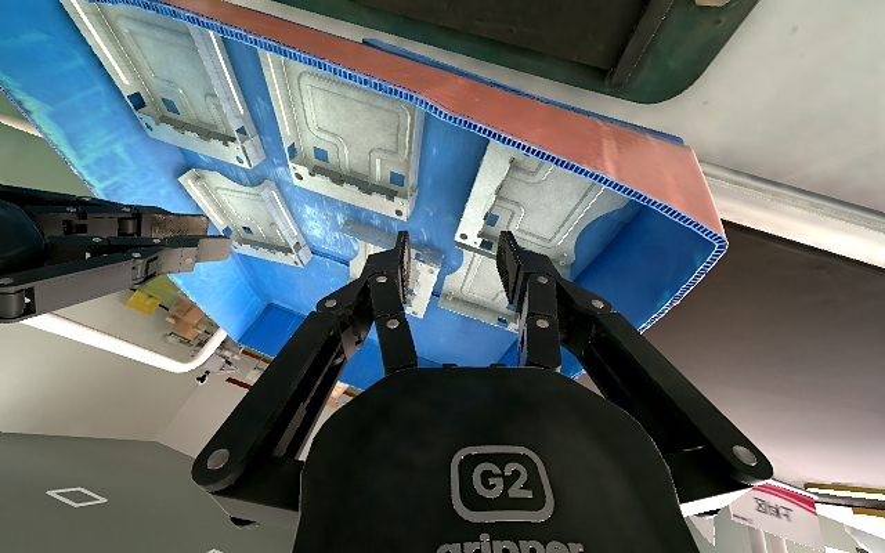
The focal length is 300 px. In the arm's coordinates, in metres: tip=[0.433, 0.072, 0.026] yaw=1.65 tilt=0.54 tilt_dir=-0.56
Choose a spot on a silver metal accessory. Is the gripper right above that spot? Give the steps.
Silver metal accessory: at (122, 33)
Where the gripper would land: (489, 158)
Offset right in the picture: about -0.315 m
Offset up in the picture: about 0.024 m
Picture right, in the arm's axes = (cos(yaw), sin(yaw)) = (cos(1.65), sin(1.65)) = (-0.079, 0.997)
Picture up, in the arm's axes = (-sin(yaw), cos(yaw)) = (-0.997, -0.079)
Move = offset right * picture right + offset up * picture up = -0.315 * (-0.079, 0.997) + 0.024 * (-0.997, -0.079) = (0.001, -0.316) m
Goal = tip + move = (0.433, 0.072) + (0.001, -0.316) = (0.434, -0.244) m
Distance to move = sqrt(0.001^2 + (-0.316)^2) = 0.316 m
Lined up (within 0.02 m)? 0.316 >= 0.02, so no
